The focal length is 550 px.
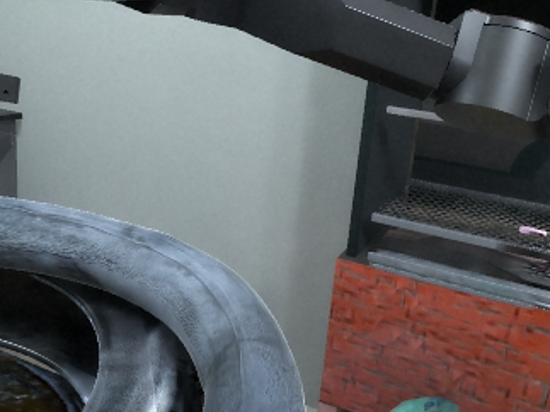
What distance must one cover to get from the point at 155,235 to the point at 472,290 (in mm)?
943

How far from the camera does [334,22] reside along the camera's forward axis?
54.5 centimetres

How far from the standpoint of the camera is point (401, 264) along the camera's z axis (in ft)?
4.185

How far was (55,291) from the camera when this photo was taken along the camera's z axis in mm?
628

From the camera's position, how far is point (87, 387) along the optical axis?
513mm

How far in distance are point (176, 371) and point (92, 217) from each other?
0.536ft

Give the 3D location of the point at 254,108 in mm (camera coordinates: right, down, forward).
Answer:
(-68, -348, 1930)

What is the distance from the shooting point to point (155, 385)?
0.377 meters

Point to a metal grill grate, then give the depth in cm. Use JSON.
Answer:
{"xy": [465, 237], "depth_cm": 121.2}

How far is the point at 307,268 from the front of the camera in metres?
1.996

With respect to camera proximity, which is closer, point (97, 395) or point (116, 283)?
point (97, 395)

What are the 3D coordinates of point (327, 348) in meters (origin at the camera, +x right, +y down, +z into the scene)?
(0.138, 0.356, 1.425)

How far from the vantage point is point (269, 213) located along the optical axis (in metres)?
2.010

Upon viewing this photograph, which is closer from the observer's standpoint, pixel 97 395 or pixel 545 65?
pixel 97 395

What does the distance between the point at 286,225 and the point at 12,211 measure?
1529 millimetres

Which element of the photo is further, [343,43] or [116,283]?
[343,43]

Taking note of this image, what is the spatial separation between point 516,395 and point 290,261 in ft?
3.121

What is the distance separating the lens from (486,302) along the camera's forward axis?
1.209 metres
